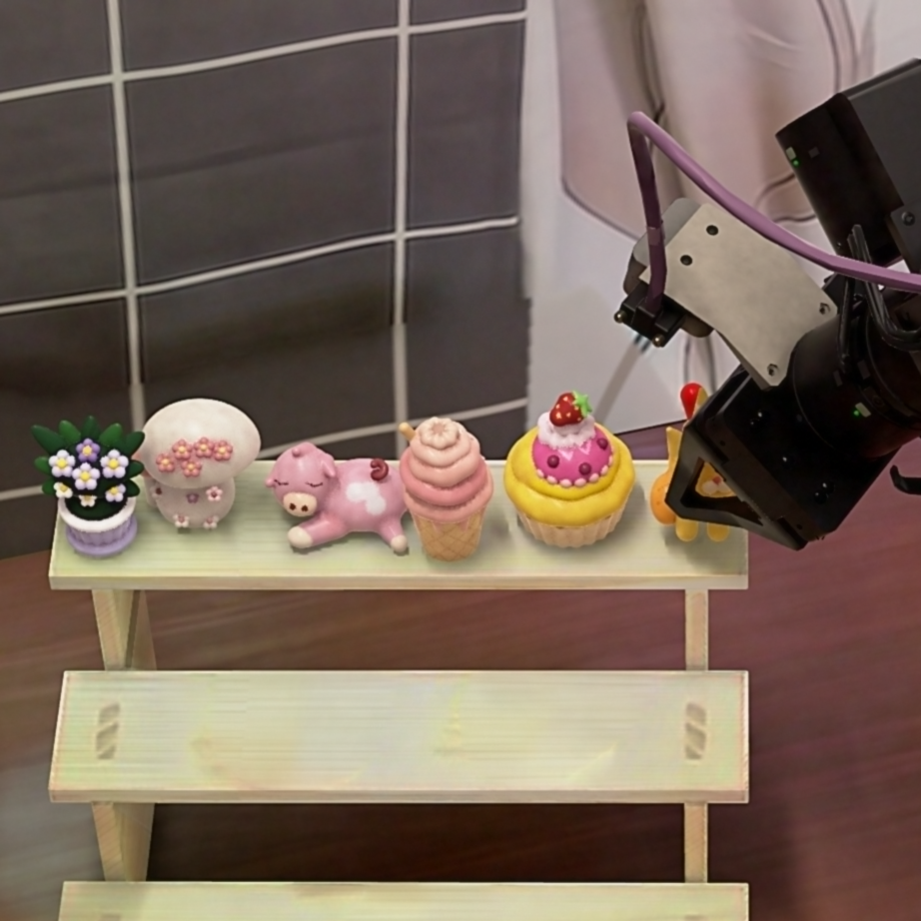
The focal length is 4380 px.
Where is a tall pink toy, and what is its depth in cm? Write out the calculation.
Pixel: (444, 511)
Edges: (402, 495), (493, 482)
Size in pixels = √((493 − 402)² + (495 − 482)²) = 92 px
True size ≈ 3.8 cm
Distance = focal length × true size / size in pixels = 4380 × 3.8 / 92 = 180.9 cm
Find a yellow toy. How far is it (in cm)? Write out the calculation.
Pixel: (575, 475)
Edges: (532, 429), (610, 532)
Size in pixels = √((610 − 532)² + (532 − 429)²) = 129 px
True size ≈ 5.4 cm
Distance = focal length × true size / size in pixels = 4380 × 5.4 / 129 = 183.3 cm
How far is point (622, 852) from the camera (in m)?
1.938
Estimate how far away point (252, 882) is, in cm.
186.7
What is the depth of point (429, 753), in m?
1.837
